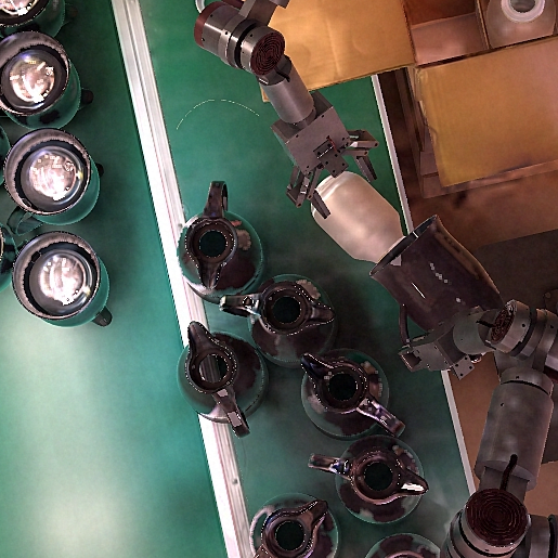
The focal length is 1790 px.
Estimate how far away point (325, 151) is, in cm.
243.3
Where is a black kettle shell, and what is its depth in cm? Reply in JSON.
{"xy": [432, 269], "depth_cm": 247.0}
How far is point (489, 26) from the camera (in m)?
2.52
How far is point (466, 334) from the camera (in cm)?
223.3
